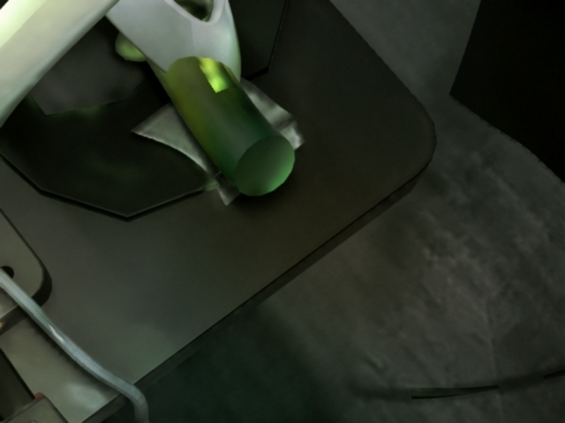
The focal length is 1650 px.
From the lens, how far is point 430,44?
1.589m

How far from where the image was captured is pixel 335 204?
605 mm

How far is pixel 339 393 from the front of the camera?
1454mm

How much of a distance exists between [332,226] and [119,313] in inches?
3.30

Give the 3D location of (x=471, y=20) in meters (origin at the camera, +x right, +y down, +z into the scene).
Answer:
(0.184, -0.186, 1.602)

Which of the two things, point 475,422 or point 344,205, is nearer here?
point 344,205

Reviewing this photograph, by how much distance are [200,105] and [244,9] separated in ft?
0.207

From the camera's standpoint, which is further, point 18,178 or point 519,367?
point 519,367

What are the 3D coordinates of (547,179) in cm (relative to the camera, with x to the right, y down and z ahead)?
(24.9, -3.0, 154.5)

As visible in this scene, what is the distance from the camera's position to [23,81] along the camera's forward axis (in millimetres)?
439

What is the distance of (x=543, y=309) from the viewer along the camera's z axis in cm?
149.7

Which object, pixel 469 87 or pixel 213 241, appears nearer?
pixel 213 241

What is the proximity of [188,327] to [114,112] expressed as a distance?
0.086 meters

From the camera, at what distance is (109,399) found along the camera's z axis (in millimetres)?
572

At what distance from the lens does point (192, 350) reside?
594 millimetres

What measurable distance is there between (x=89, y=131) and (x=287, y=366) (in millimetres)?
875

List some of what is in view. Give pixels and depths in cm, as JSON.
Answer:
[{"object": "white loop handle", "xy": [174, 34], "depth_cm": 58.6}]

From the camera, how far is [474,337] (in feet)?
4.862
